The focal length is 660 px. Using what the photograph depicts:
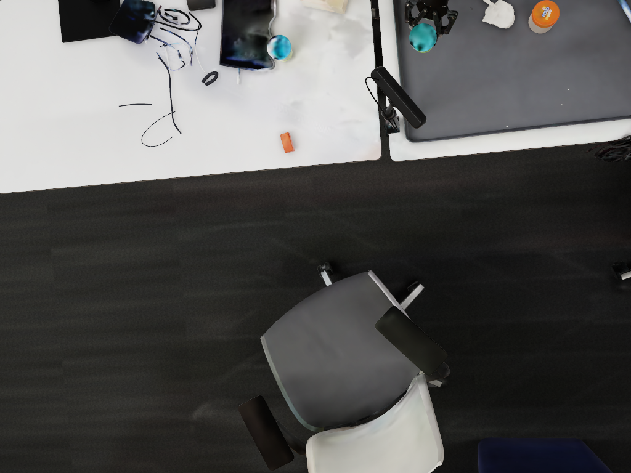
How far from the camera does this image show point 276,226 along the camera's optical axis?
2.826 m

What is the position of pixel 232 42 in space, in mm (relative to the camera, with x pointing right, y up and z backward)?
(-259, 601, -2046)

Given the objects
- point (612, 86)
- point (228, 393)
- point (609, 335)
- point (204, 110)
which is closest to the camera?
point (612, 86)

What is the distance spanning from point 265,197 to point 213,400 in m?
0.926

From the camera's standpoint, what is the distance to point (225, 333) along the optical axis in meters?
2.885

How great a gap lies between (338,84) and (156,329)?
1.495 m

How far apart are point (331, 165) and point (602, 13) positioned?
4.005 feet

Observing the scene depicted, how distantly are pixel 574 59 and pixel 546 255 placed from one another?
984 mm

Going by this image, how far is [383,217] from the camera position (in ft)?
9.026

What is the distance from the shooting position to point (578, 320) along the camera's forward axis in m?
2.646

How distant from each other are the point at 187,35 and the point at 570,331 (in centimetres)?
184.6

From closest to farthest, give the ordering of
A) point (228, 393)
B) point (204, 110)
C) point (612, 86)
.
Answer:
1. point (612, 86)
2. point (204, 110)
3. point (228, 393)

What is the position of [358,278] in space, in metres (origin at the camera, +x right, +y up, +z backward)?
(0.151, -0.146, -2.320)

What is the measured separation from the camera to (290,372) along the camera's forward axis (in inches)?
92.41

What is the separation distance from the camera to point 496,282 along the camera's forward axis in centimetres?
269.0

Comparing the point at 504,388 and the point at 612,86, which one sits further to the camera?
the point at 504,388

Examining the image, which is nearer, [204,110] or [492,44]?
[492,44]

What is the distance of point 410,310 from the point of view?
9.028ft

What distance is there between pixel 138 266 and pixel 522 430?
1779 millimetres

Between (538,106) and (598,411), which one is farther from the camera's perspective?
(598,411)

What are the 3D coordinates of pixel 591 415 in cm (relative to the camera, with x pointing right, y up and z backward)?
(111.2, -72.0, -265.5)

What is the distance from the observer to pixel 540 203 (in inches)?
104.26

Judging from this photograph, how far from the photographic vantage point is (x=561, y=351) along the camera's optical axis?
266.2cm
